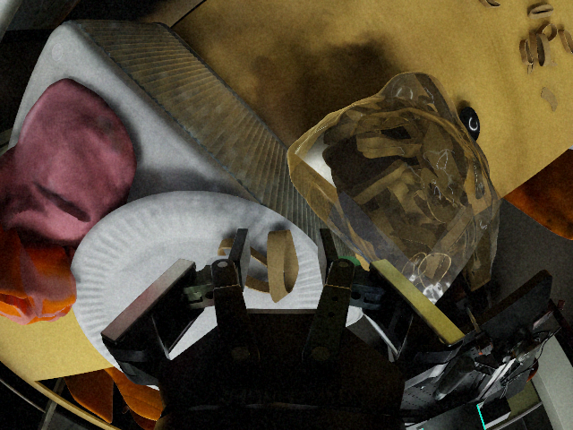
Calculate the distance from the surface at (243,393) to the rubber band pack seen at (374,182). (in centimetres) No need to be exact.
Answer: Close to 15 cm.
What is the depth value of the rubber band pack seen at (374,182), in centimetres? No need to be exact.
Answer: Approximately 18 cm.
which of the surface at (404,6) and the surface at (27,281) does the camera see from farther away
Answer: The surface at (404,6) sits farther back.
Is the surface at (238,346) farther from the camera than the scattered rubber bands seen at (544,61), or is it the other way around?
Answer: My answer is the scattered rubber bands seen at (544,61).
